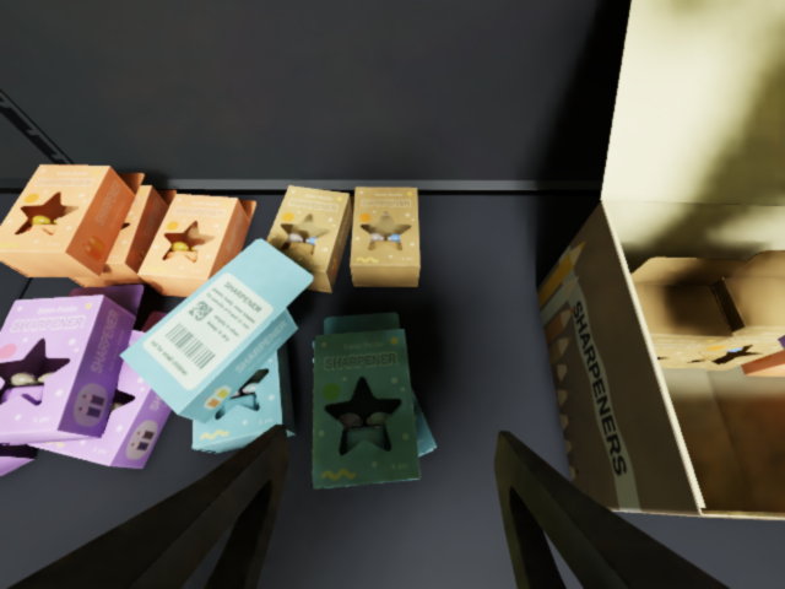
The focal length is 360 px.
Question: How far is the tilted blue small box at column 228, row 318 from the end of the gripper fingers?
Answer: The gap is 0.138 metres.

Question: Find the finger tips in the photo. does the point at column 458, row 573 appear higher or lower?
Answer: In the photo, the point at column 458, row 573 appears lower than the finger tips.

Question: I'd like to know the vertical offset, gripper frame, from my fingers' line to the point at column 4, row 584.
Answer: Approximately 0.139 metres down.

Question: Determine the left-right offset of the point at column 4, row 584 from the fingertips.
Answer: From here, 0.214 metres left.

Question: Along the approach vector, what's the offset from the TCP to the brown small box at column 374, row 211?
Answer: That'd be 0.203 metres.

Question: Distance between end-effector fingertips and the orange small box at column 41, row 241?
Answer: It measures 0.266 metres.

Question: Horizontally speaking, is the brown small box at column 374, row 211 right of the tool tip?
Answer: no

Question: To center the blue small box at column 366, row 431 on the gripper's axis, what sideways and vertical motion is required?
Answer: Shift 0.014 metres left and 0.048 metres down.

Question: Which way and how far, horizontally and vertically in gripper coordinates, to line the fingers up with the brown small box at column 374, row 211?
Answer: It's 0.018 metres left and 0.037 metres up.

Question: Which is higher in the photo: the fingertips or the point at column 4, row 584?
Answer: The fingertips are higher in the photo.

